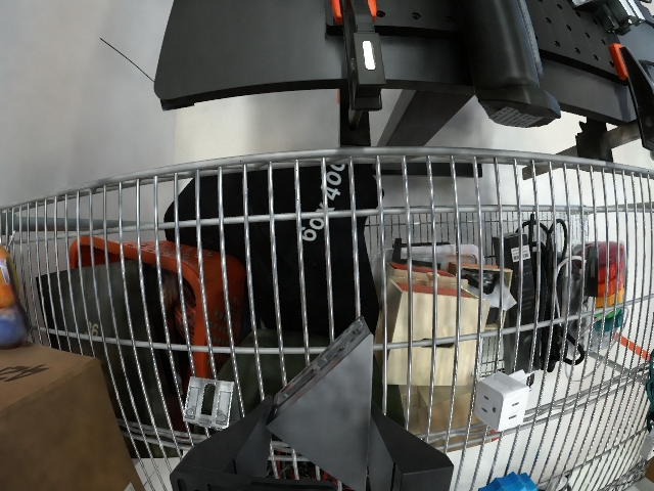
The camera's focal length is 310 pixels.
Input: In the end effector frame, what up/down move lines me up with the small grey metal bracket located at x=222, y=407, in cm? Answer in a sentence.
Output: The up/down offset of the small grey metal bracket located at x=222, y=407 from the tool axis, in the end effector's frame, is 3.0 cm down.
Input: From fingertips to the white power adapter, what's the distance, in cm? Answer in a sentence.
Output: Right now, the white power adapter is 14.3 cm from the gripper tips.
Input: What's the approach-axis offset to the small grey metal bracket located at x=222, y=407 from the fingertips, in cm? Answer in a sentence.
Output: Depth-wise, along the approach, the small grey metal bracket located at x=222, y=407 lies in front of the fingers by 4.9 cm.
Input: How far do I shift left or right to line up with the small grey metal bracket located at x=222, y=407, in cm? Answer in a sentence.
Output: The left/right displacement of the small grey metal bracket located at x=222, y=407 relative to the tool tip is 7.8 cm to the left.
